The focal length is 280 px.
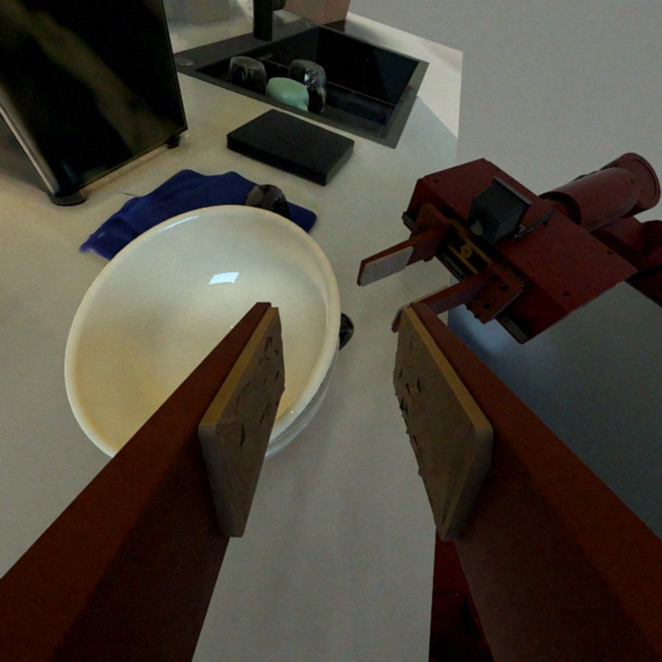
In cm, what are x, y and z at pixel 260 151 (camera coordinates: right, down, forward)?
(-8.8, -22.4, 34.4)

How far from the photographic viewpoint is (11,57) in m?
0.178

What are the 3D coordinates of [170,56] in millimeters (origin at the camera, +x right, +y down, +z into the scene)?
(-162, -277, 278)

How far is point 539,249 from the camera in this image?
7.20 inches

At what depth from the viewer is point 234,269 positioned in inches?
5.90

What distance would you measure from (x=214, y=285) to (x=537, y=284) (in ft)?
0.625

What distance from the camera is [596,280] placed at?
17.2cm

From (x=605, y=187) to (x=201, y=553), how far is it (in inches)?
13.17

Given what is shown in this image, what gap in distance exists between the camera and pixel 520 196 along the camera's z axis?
0.509ft

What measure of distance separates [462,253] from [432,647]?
0.861m

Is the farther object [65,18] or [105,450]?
[65,18]

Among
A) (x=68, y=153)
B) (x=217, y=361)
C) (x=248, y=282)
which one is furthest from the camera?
(x=68, y=153)

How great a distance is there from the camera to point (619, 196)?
0.739 feet

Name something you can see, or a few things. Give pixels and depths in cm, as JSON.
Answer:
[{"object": "black rectangular slab", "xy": [298, 141], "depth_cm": 37.3}]

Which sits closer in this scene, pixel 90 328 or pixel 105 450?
pixel 105 450

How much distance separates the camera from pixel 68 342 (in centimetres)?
10.5

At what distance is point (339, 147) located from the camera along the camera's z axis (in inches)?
15.23

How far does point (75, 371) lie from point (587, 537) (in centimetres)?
13.9
